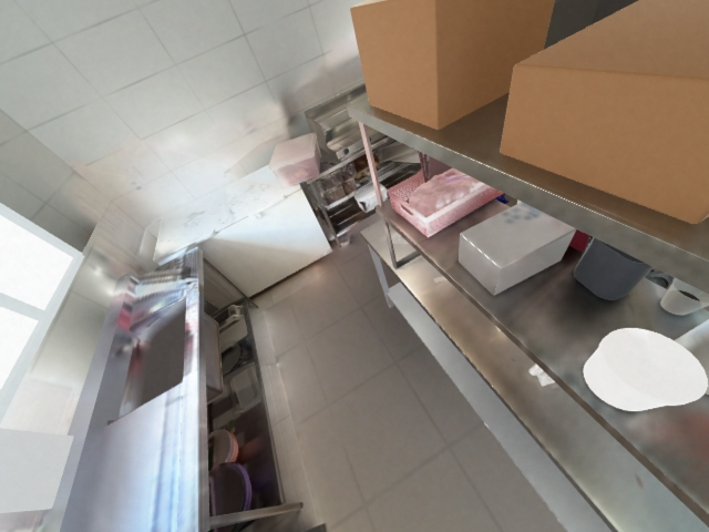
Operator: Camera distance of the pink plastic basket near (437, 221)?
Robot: About 0.811 meters.
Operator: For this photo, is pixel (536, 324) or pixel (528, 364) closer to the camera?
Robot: Pixel (536, 324).
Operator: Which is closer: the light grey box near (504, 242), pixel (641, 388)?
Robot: Pixel (641, 388).
